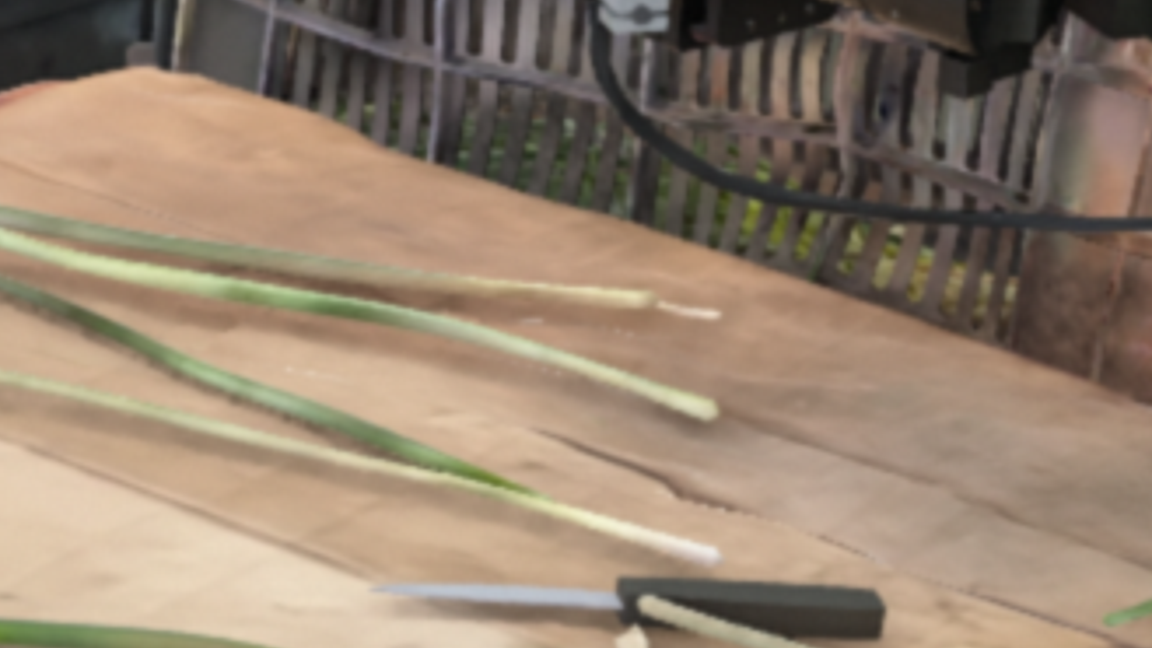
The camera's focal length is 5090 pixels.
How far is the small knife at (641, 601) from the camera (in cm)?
170.3
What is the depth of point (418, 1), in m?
2.42
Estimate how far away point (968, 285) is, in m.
2.35
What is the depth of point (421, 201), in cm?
204.9
